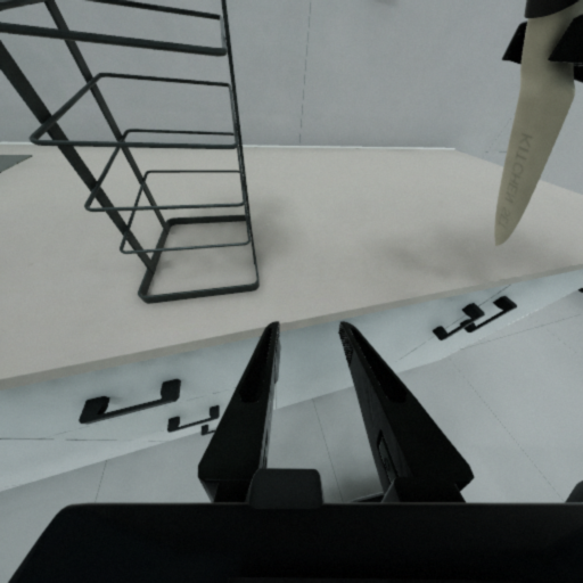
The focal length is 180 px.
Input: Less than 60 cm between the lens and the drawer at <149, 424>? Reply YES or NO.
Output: YES
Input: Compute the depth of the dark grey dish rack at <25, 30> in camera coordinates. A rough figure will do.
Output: 7 cm
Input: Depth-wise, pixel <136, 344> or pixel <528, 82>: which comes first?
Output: pixel <528, 82>
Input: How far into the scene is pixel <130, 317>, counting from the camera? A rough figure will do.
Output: 16 cm
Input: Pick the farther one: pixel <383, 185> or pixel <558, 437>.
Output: pixel <558, 437>
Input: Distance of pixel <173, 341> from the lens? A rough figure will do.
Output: 15 cm
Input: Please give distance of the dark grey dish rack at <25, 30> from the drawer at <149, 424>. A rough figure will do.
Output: 54 cm
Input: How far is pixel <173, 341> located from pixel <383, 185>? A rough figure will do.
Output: 49 cm
